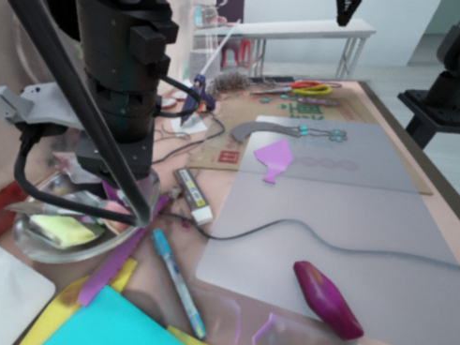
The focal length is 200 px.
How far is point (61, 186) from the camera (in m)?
0.28
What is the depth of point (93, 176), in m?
0.27
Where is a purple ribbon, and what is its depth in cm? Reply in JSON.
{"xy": [116, 261], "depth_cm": 23.0}
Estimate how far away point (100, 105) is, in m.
0.16
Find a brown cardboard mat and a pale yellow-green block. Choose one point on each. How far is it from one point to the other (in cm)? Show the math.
Brown cardboard mat: at (213, 151), depth ≈ 39.4 cm
Pale yellow-green block: at (72, 230), depth ≈ 22.5 cm
Gap across the image ≈ 20.2 cm
Depth gap = 39.4 − 22.5 = 16.9 cm
Total distance = √(gap across the image² + depth gap²) = √(20.2² + 16.9²) = 26.3 cm
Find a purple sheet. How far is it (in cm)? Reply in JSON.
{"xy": [281, 159], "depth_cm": 35.4}
